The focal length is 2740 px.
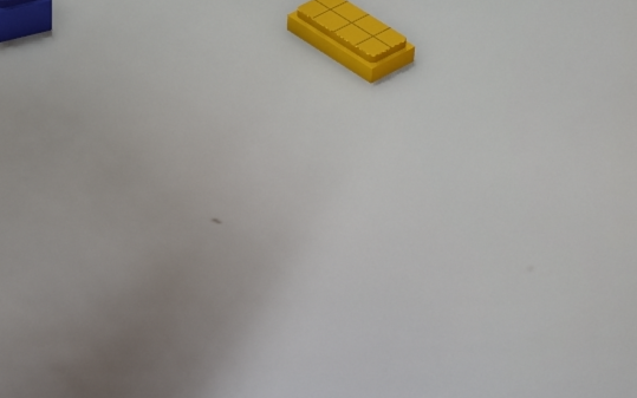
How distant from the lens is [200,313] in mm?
1262

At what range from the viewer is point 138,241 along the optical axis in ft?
4.269

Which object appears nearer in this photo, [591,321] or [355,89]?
[591,321]

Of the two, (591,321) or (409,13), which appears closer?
(591,321)

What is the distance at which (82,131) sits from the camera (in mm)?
1367

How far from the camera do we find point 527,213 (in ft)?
4.380

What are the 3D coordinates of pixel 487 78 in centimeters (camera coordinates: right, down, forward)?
(8.7, -6.2, 142.3)

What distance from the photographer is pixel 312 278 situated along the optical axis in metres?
1.287

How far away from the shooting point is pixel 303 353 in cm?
124.4

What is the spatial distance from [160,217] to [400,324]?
0.134 m

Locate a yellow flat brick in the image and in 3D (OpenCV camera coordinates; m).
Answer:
(356, 39), at (0.020, -0.083, 1.419)

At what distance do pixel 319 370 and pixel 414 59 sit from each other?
0.253m

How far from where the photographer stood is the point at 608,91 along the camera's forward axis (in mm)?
1420

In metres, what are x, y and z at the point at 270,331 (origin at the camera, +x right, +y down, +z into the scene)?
(-0.022, 0.061, 1.255)

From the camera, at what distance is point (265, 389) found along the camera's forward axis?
1.224 metres

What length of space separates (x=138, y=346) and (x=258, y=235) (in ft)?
0.326

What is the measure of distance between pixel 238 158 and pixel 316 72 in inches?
3.39

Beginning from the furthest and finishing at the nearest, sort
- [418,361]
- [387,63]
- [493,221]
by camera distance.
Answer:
1. [387,63]
2. [493,221]
3. [418,361]
